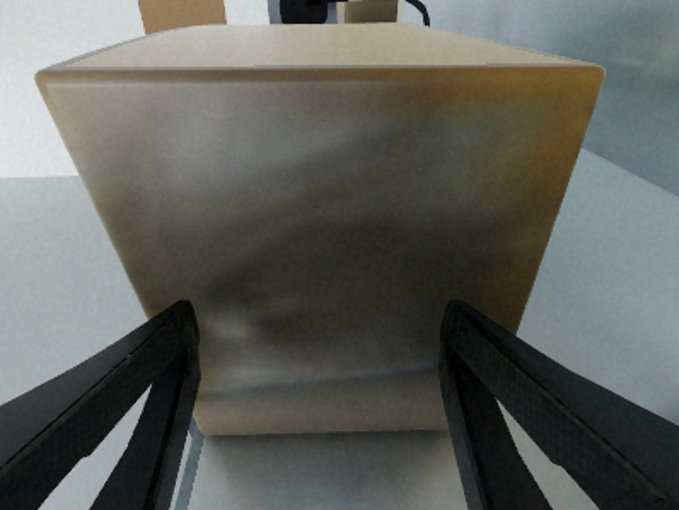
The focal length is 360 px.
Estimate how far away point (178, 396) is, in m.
0.092
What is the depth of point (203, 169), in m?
0.087
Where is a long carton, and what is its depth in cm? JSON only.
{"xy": [265, 150], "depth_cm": 8.4}
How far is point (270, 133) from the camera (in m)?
0.082
